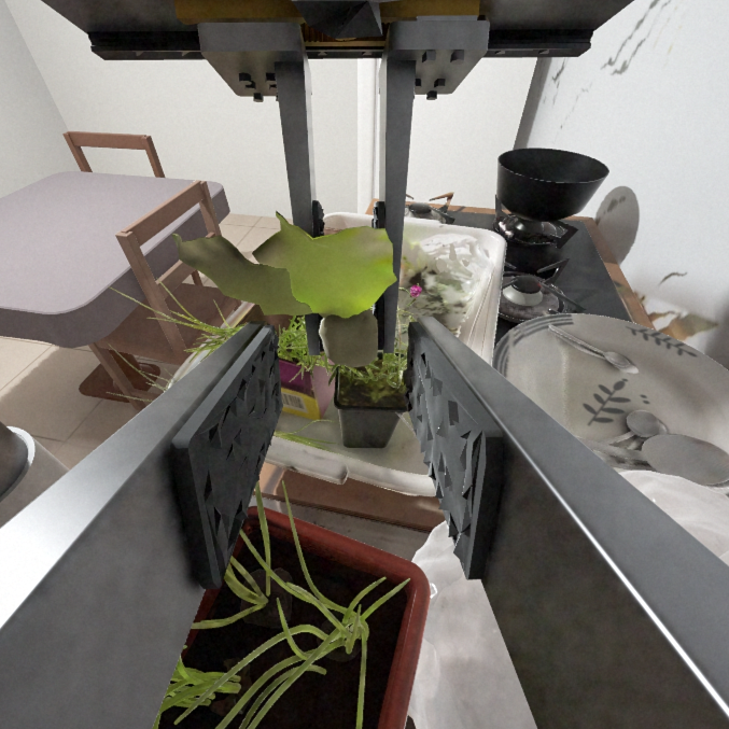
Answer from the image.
The distance from the camera to the black cooking pot at x=549, y=198 is 66.1 centimeters.
Measured from the camera, the closer of point x=200, y=17 and the green chive seedling at x=341, y=644 is point x=200, y=17.
The scene depth at point x=179, y=666 is 15.0 centimeters.
The scene depth at point x=345, y=396 is 30.7 centimeters.
Weighing the wooden furniture at x=148, y=141 against the lettuce seedling at x=363, y=266 for camera distance, the nearer is the lettuce seedling.
